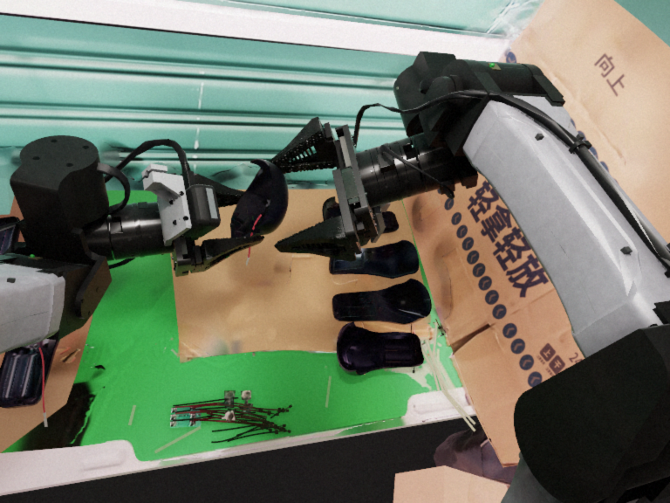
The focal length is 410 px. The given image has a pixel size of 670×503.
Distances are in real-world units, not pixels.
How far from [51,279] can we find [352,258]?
0.25 meters

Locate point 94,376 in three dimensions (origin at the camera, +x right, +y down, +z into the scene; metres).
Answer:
(-0.304, 0.158, 0.515)

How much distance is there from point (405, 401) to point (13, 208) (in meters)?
0.64

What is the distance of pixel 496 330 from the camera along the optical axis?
56.3cm

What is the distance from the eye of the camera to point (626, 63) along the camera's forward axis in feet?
1.33

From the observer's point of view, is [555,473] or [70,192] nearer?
[555,473]

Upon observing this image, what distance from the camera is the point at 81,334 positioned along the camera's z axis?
0.54 meters

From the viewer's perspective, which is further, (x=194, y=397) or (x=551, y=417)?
(x=194, y=397)

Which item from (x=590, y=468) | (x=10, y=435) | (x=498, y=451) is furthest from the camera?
(x=498, y=451)

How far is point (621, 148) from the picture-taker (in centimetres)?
41.3

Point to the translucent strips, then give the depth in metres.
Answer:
(437, 372), 0.613 metres

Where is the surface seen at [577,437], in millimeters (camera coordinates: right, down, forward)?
(130, 100, 219)

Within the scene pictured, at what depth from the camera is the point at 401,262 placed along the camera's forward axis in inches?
26.89

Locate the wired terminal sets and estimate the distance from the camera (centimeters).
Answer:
(193,415), 51.0 centimeters

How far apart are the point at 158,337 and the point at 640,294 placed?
0.54 metres

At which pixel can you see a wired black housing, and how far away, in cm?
[260,216], 46.4 cm

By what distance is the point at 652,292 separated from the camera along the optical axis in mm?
200

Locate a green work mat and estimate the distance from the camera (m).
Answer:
(112, 368), 0.525 m

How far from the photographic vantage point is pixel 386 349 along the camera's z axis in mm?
601

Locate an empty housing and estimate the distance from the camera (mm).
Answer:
[386,351], 596 mm

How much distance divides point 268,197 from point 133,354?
0.933 ft

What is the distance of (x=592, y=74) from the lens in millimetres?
437
